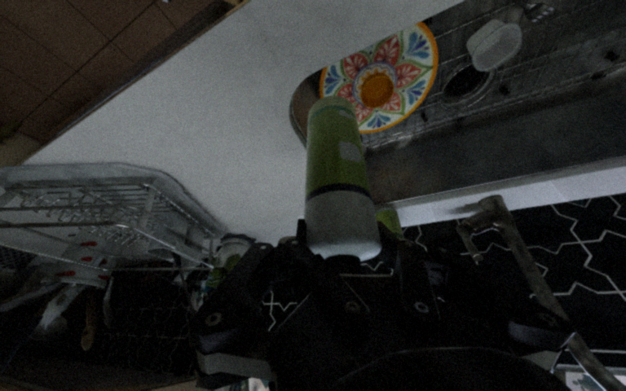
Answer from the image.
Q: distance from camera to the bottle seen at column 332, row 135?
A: 0.185m or so.
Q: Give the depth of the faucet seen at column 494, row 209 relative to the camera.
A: I'd say 0.465m.
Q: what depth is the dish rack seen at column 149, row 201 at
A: Roughly 0.402m from the viewpoint.
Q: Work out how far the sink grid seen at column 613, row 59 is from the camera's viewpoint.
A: The camera is 0.425m from the sink grid seen at column 613, row 59.
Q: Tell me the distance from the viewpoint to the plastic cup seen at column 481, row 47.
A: Maybe 0.363m.
